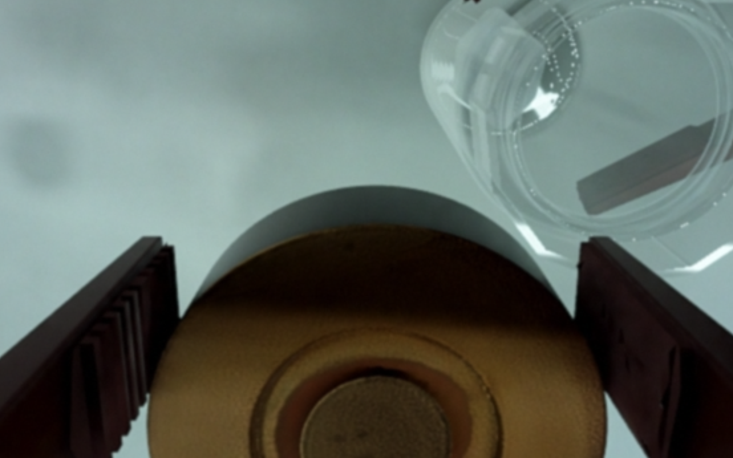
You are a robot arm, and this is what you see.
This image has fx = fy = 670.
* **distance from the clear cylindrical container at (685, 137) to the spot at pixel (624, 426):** 222mm.
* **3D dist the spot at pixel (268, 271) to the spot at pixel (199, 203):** 235mm.
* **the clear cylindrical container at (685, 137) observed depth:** 203mm.
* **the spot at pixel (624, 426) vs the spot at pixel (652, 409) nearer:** The spot at pixel (652, 409).
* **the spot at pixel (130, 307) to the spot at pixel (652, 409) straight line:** 80mm.
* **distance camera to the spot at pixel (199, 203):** 333mm.
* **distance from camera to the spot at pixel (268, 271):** 109mm.
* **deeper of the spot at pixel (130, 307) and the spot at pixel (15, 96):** The spot at pixel (15, 96).
